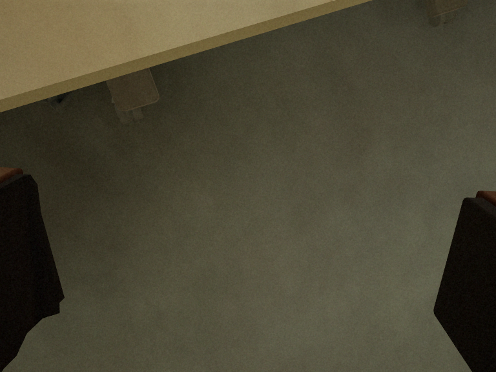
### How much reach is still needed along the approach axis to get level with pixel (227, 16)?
Estimated 9.8 cm.

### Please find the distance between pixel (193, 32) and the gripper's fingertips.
The gap is 10.4 cm.

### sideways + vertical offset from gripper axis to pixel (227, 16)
1.0 cm left and 4.5 cm up to line up with pixel (227, 16).

